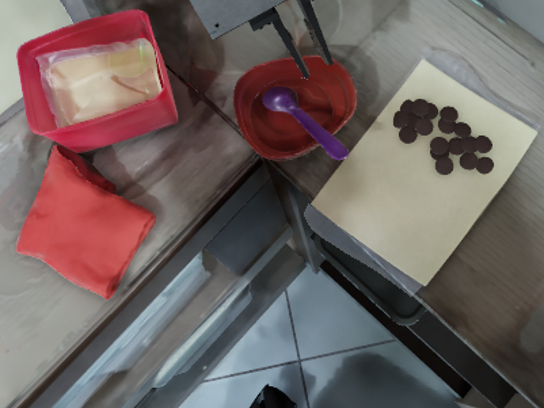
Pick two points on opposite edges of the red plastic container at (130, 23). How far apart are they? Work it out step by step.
Physical span ≈ 16.2 cm
Opposite edges: (24, 103), (164, 63)
Span in pixels = √((164 - 24)² + (103 - 63)²) = 146 px
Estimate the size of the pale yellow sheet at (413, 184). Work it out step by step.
Physical span ≈ 26.1 cm
Opposite edges: (356, 258), (488, 90)
Span in pixels = √((488 - 356)² + (258 - 90)²) = 214 px
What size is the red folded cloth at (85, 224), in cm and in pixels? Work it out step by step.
Physical span ≈ 13.4 cm
Opposite edges: (36, 197), (136, 252)
Span in pixels = √((136 - 36)² + (252 - 197)²) = 114 px
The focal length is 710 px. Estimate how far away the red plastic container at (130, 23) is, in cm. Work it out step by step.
Distance from the camera = focal length × physical span / span in pixels = 710 × 16.2 / 146 = 78.8 cm
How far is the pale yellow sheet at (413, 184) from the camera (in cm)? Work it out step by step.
Distance from the camera = focal length × physical span / span in pixels = 710 × 26.1 / 214 = 86.6 cm
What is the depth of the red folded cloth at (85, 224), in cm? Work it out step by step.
Distance from the camera = focal length × physical span / span in pixels = 710 × 13.4 / 114 = 83.5 cm
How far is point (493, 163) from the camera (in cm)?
83.7
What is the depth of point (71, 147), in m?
0.839
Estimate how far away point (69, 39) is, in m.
0.824
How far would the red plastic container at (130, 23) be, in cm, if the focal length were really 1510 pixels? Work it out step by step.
Distance from the camera = focal length × physical span / span in pixels = 1510 × 16.2 / 146 = 167.5 cm
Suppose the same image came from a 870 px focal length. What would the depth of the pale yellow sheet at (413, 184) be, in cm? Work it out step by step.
Distance from the camera = focal length × physical span / span in pixels = 870 × 26.1 / 214 = 106.1 cm
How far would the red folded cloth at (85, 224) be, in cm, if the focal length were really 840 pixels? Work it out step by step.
Distance from the camera = focal length × physical span / span in pixels = 840 × 13.4 / 114 = 98.7 cm
